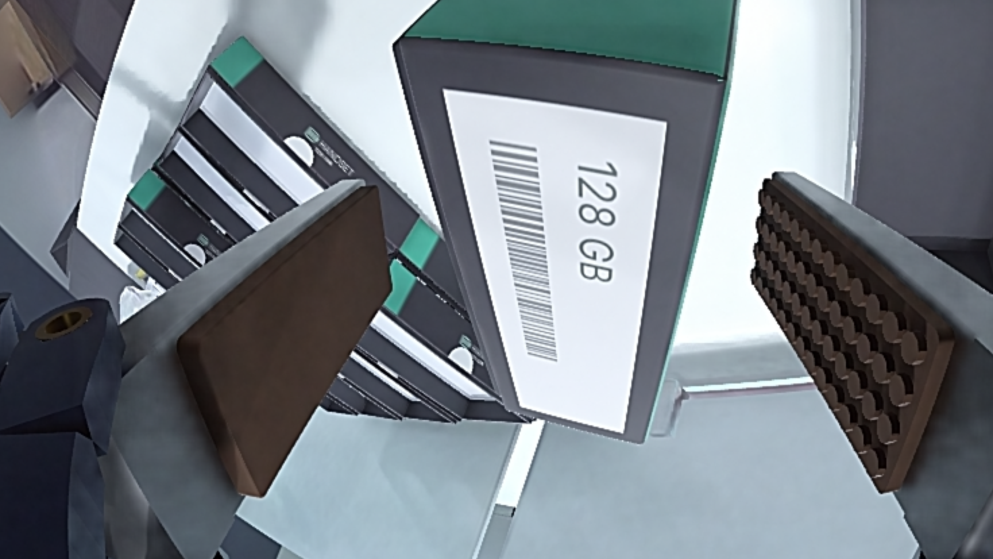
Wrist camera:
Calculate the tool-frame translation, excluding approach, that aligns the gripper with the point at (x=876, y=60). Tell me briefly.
Move 145 mm right and 32 mm up.
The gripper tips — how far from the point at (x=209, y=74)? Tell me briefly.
I estimate 342 mm.
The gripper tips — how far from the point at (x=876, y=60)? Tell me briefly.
I estimate 211 mm.
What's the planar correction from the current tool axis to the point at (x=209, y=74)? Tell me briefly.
The gripper should go 249 mm left and 29 mm up.
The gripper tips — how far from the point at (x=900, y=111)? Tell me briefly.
I estimate 229 mm.
